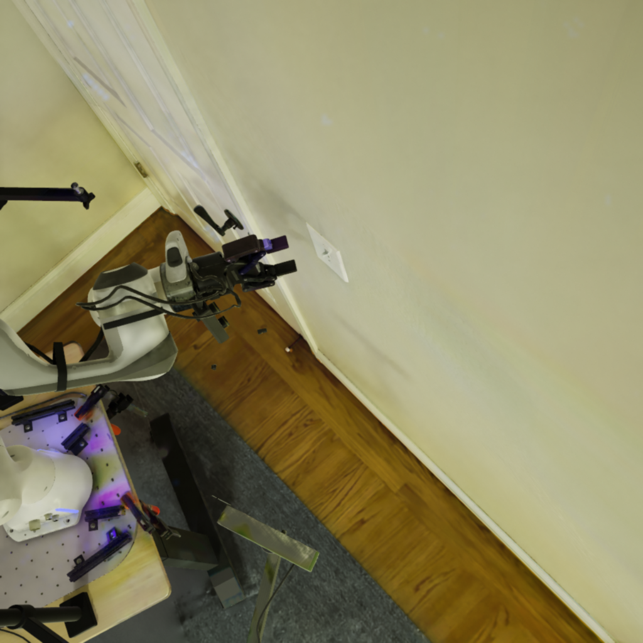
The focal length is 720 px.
How far does the camera sit from the light switch plate @ [319, 240] in cm? A rough figure will do. Don't use digits. Answer: One hundred twenty-three centimetres
How far away from the viewer does the point at [542, 284] sit in cm? A rough figure will do. Don't use digits. Answer: Sixty-seven centimetres
Which is nearer to the camera, would you say: the point at [525, 385] or the point at [228, 278]? Answer: The point at [525, 385]
Which is the more distant of the point at [392, 318] and the point at [206, 41]? Answer: The point at [392, 318]
Camera distance of the point at [337, 242] in cm? A rough figure will do. Don't use digits. Answer: One hundred fifteen centimetres
Please tell me the depth of the point at [540, 466] as seen from the camera. Use cm. A rough figure will do. Don't use digits. Answer: One hundred twenty centimetres
